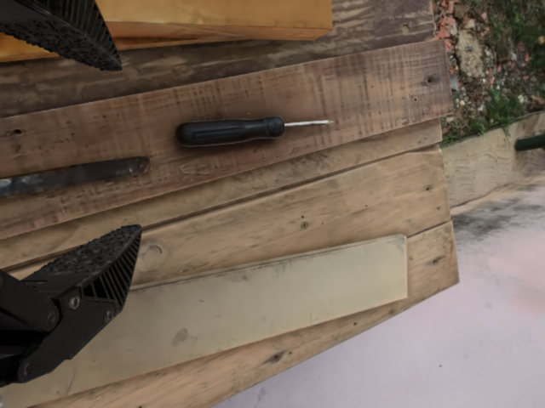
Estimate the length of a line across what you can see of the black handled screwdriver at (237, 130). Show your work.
True span ≈ 13.5 cm
Edge pixels: (174, 135), (327, 124)
Span in the image = √((327 − 174)² + (135 − 124)²) = 153 px
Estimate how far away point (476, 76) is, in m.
1.535
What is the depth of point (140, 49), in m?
0.256
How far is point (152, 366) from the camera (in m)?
0.281
